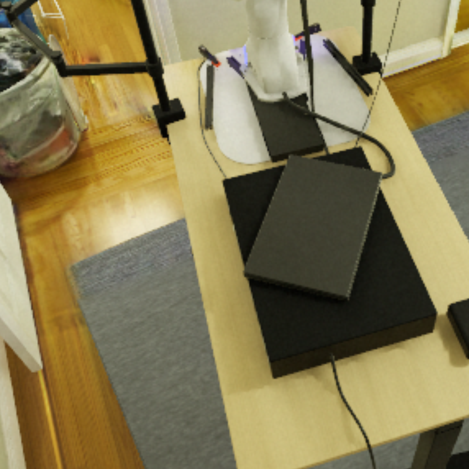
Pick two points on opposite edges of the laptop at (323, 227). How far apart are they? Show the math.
Real size: about 23.0 cm
Endpoints: (267, 212), (365, 239)
Size in the image = sqrt((365 - 267)^2 + (239 - 212)^2) = 102 px
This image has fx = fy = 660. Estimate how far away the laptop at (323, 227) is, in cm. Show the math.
Distance from the camera = focal length * real size / size in the image = 660 * 23.0 / 102 = 148.8 cm
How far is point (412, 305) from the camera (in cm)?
136.5
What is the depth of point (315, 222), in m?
1.480
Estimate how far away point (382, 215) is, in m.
1.512
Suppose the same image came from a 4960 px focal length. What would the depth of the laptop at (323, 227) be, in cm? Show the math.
Distance from the camera = focal length * real size / size in the image = 4960 * 23.0 / 102 = 1118.4 cm
